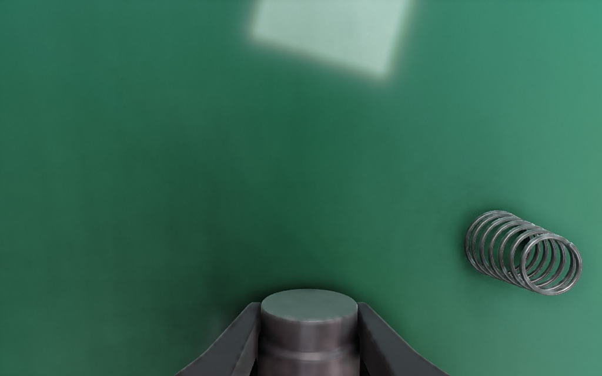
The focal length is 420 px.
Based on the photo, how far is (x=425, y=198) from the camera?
121 millimetres

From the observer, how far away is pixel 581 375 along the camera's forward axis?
0.124 metres

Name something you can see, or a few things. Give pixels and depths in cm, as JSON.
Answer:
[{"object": "coil spring", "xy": [533, 228], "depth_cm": 10.4}]

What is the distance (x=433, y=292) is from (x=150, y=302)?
0.082 metres

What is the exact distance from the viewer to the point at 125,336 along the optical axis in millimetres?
123

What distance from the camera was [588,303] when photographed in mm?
123

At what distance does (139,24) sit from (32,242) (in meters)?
0.069

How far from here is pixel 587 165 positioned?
12.1 cm

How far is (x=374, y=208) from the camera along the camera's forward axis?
0.397 feet

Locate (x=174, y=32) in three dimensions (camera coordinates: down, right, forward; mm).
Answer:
(-43, -35, 118)

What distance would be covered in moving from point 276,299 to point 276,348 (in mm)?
14

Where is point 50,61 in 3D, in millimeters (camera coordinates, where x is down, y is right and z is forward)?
(-35, -70, 119)

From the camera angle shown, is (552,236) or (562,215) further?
(562,215)

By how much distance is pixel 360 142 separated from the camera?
0.394ft

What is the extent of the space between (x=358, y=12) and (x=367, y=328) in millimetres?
84

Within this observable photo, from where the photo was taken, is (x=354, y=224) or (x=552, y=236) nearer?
(x=552, y=236)

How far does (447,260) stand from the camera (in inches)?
4.80
